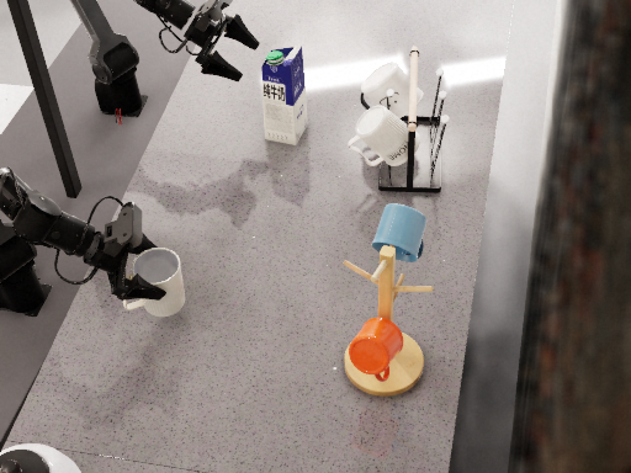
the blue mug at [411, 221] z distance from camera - 1.48 metres
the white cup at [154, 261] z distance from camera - 1.70 metres
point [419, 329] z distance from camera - 1.71 metres
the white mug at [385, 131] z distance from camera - 1.85 metres
